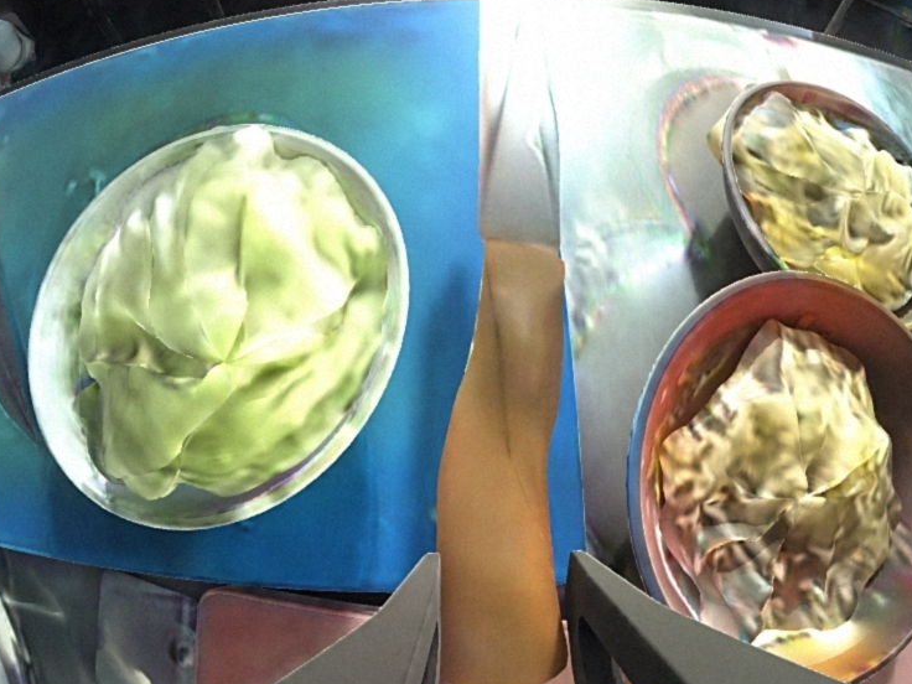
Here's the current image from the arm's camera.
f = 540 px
Along the gripper's own axes, the cabbage at pixel x=238, y=348 is offset from the fingertips by 78mm left, 34mm up and 59mm forward.
